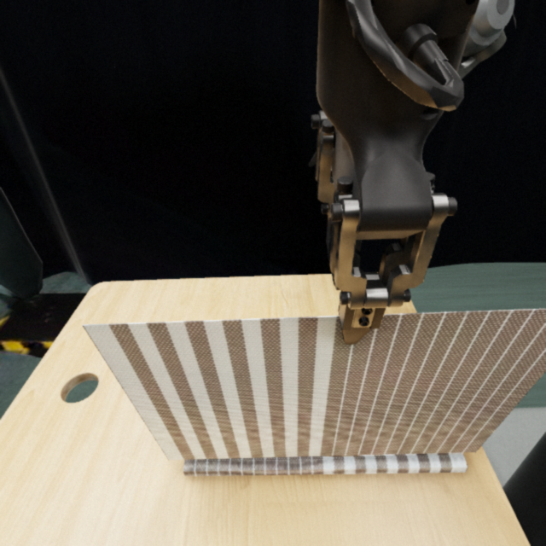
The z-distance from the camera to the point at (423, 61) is 0.094 meters.
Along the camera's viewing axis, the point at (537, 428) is 0.778 meters out.
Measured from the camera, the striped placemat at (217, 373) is 0.243 meters away.
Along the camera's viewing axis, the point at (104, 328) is 0.209 meters out.
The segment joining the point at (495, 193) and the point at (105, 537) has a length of 1.772 meters.
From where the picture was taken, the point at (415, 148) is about 0.120 meters away.
